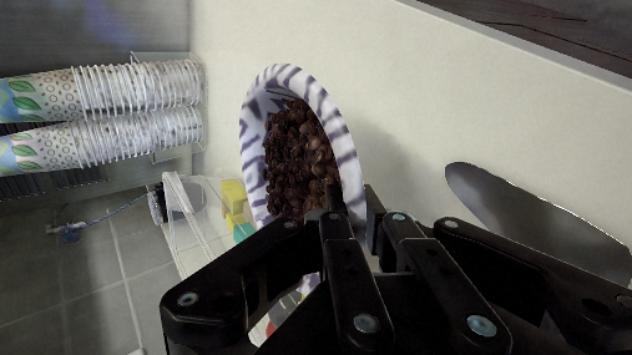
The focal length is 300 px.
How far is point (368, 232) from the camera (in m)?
0.14
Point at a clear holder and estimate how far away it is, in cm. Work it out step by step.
Position in the image: (175, 97)
Edge pixels: (165, 52), (185, 155)
Apparent size = √((185 − 165)² + (155 − 52)²) = 105 px
Actual size ≈ 20.3 cm
Distance from the camera = focal length × actual size / apparent size = 300 × 20.3 / 105 = 58.0 cm
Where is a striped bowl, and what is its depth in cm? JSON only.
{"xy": [286, 82], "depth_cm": 16.7}
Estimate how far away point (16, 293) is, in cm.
56.1
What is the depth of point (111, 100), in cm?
49.0
